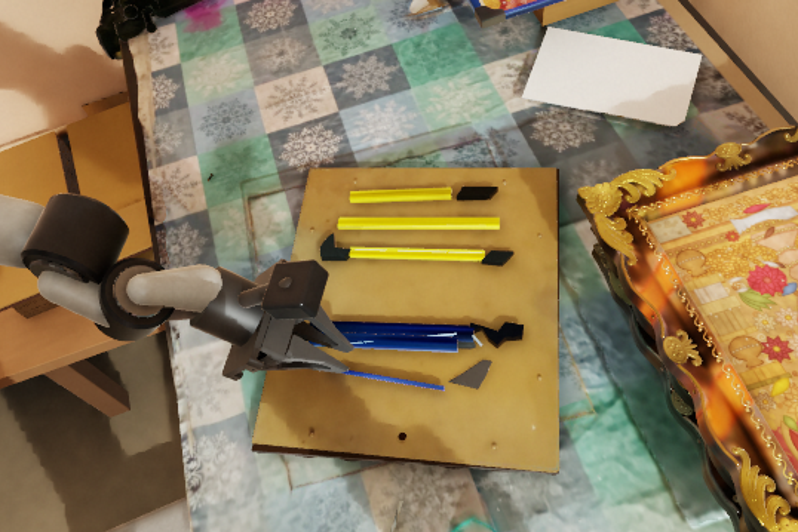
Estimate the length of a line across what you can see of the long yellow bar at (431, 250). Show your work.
Actual size ≈ 21.0 cm
Edge pixels: (320, 246), (514, 253)
Apparent size = √((514 − 320)² + (253 − 246)²) = 194 px
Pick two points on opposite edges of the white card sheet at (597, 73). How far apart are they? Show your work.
Actual size ≈ 19.0 cm
Edge pixels: (535, 62), (692, 91)
Apparent size = √((692 − 535)² + (91 − 62)²) = 160 px
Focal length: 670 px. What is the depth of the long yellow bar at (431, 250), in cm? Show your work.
Depth = focal length × actual size / apparent size = 670 × 21.0 / 194 = 72.5 cm
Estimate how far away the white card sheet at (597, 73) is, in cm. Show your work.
Depth = focal length × actual size / apparent size = 670 × 19.0 / 160 = 79.6 cm
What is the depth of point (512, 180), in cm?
76.0
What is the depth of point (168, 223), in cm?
82.8
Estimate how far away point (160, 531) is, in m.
1.179
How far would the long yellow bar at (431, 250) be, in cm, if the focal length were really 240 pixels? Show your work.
Depth = focal length × actual size / apparent size = 240 × 21.0 / 194 = 26.0 cm
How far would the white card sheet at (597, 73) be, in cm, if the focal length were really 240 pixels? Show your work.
Depth = focal length × actual size / apparent size = 240 × 19.0 / 160 = 28.5 cm
